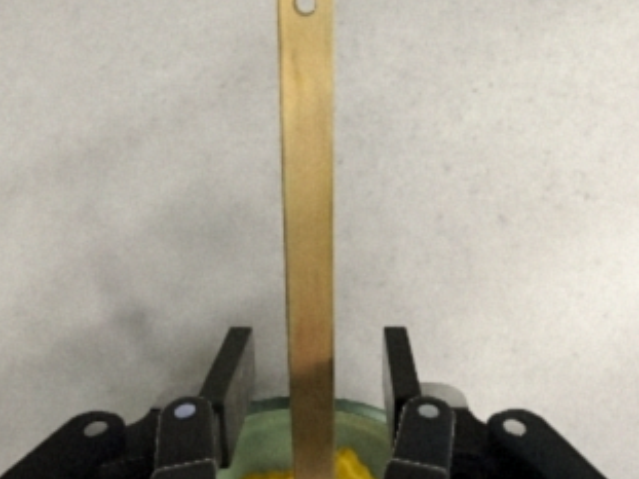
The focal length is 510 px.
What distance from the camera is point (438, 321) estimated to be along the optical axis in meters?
0.275

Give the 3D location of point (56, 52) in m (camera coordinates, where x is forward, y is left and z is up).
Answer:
(0.296, 0.151, 0.109)

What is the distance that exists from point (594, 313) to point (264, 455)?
0.187 meters

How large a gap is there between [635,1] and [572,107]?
0.255 feet

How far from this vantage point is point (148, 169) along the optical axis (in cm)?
28.8

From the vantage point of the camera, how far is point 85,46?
0.295 m

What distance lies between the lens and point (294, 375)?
0.557 feet

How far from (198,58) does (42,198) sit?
0.382ft

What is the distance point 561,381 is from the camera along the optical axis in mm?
270

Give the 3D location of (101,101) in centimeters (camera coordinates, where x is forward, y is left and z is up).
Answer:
(29.2, 12.3, 8.0)

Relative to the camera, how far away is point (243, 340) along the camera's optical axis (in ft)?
0.511

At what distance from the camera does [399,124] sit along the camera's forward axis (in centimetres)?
28.4

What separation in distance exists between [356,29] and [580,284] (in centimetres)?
19.0

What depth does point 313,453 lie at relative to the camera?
188mm
